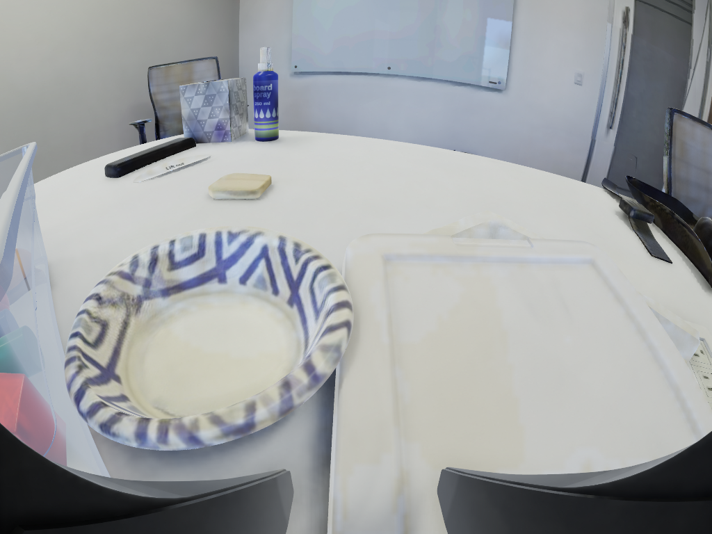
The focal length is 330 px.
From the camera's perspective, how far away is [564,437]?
10.7cm

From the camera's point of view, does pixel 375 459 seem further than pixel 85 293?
No

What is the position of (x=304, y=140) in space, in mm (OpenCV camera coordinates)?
(-101, -251, 624)

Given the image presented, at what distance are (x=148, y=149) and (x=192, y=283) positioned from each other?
0.477 meters

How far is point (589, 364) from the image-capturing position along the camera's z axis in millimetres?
135

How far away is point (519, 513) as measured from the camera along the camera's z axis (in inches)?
1.60

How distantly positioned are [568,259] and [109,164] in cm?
63.6

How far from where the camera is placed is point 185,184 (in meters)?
0.399

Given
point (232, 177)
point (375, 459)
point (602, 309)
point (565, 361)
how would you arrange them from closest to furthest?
point (375, 459), point (565, 361), point (602, 309), point (232, 177)

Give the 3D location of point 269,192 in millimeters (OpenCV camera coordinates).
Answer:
(-101, -88, 374)

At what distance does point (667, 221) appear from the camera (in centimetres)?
36.5

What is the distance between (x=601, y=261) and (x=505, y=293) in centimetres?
9.7

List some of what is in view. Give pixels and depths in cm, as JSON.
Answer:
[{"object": "black elongated bar", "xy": [124, 170], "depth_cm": 44.4}, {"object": "tissue box", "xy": [204, 121], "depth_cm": 59.1}, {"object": "black bag", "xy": [697, 245], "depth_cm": 28.5}, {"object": "blue patterned white dish", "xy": [181, 342], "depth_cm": 17.0}, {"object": "blue spray bottle", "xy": [269, 106], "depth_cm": 57.4}]

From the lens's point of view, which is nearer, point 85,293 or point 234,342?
point 234,342

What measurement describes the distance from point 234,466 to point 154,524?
0.112 m

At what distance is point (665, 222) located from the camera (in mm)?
372

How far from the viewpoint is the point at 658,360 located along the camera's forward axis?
129mm

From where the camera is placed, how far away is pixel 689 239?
1.005 ft
